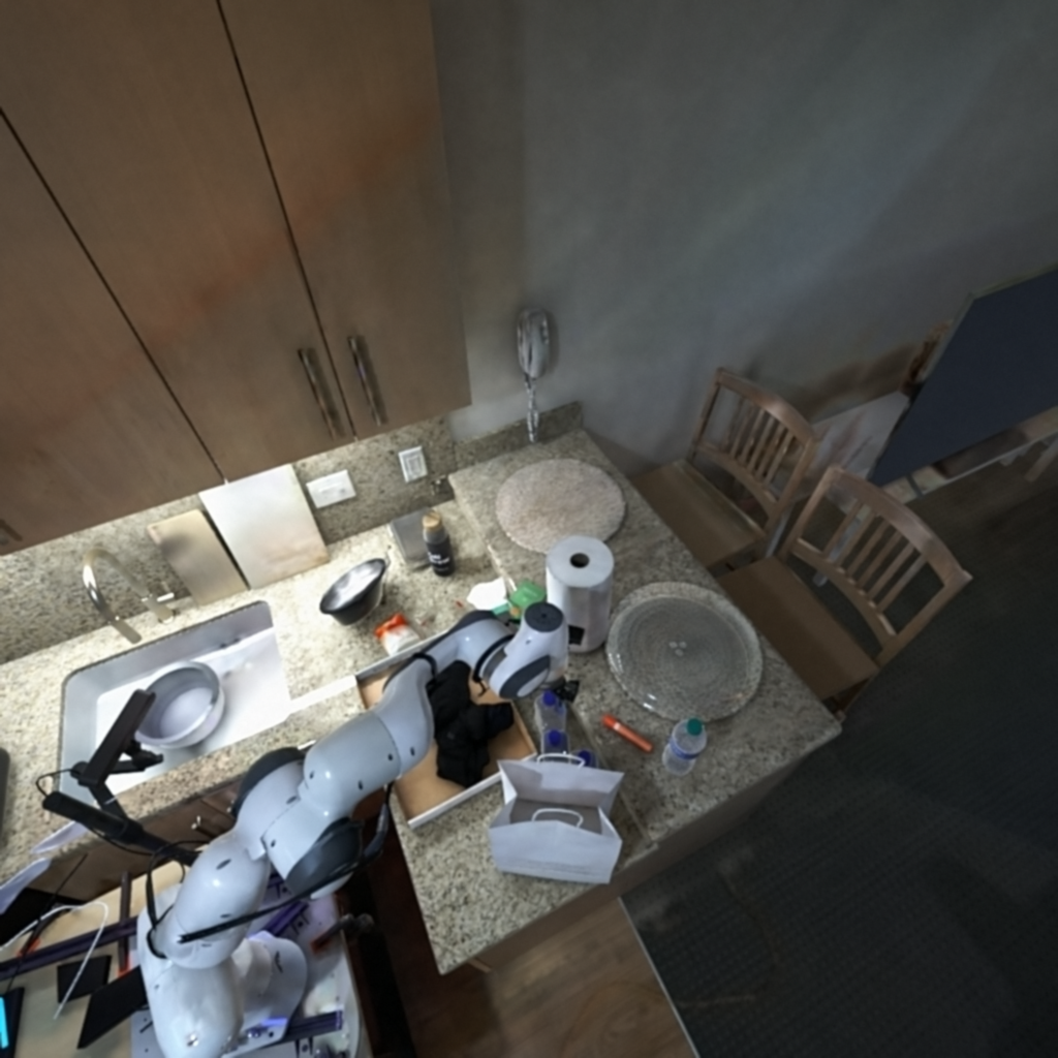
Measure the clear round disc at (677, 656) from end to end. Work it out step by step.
Actual size ≈ 32.8 cm
Edge pixels: (613, 625), (742, 689)
Size in the image = √((742 - 613)² + (689 - 625)²) = 144 px
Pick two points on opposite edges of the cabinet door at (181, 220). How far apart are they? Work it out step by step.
Actual size ≈ 27.4 cm
Edge pixels: (88, 250), (275, 190)
Size in the image = √((275 - 88)² + (250 - 190)²) = 196 px
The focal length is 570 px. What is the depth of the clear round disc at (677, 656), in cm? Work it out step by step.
Depth = focal length · actual size / size in the image = 570 · 32.8 / 144 = 129.8 cm
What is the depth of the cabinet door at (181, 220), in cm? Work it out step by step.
Depth = focal length · actual size / size in the image = 570 · 27.4 / 196 = 79.7 cm
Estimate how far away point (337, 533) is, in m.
1.79
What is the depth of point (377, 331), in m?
1.08
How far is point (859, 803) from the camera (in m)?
2.04
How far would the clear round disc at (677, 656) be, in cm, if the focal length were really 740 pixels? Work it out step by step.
Depth = focal length · actual size / size in the image = 740 · 32.8 / 144 = 168.6 cm
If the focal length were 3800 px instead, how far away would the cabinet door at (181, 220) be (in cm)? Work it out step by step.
Depth = focal length · actual size / size in the image = 3800 · 27.4 / 196 = 531.2 cm
